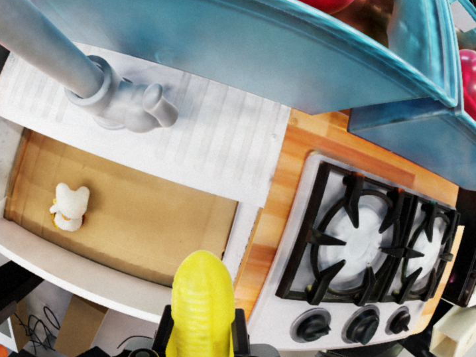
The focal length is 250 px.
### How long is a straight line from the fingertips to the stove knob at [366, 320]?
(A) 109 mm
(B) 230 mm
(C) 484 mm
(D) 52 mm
(B) 230 mm

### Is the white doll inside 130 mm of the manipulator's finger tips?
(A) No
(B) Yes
(A) No

